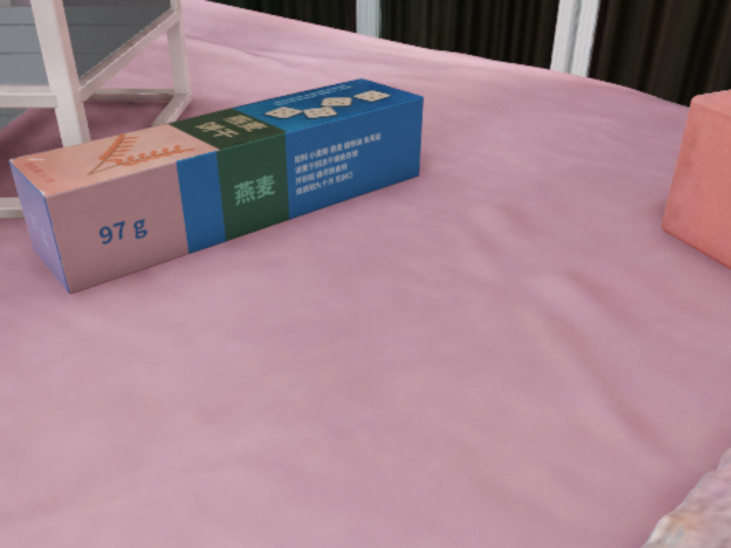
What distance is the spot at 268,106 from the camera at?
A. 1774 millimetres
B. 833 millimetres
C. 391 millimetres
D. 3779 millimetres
C
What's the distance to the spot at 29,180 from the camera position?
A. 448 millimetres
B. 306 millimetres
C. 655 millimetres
B
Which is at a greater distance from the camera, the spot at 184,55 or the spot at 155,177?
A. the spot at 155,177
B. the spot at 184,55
B
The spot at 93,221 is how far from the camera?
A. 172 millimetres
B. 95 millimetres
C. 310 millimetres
C
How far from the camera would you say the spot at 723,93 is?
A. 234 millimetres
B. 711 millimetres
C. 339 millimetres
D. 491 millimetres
C
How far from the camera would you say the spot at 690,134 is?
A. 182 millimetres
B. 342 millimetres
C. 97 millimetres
B
